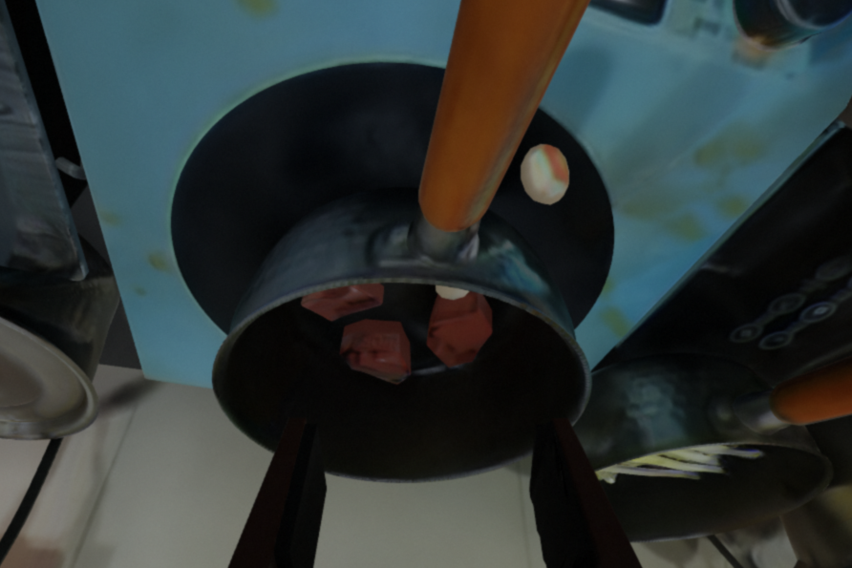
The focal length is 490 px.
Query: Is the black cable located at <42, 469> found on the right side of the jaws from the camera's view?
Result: no
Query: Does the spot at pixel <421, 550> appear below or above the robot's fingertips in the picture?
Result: below
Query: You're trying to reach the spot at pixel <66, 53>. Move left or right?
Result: left
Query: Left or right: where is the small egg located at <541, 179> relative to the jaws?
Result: right
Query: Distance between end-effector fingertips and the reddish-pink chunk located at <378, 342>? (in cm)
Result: around 18.0 cm
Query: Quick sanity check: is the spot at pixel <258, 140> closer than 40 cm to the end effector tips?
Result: yes
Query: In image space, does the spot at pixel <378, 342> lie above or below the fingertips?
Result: above
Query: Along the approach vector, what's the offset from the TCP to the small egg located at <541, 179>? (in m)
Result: around 0.134 m
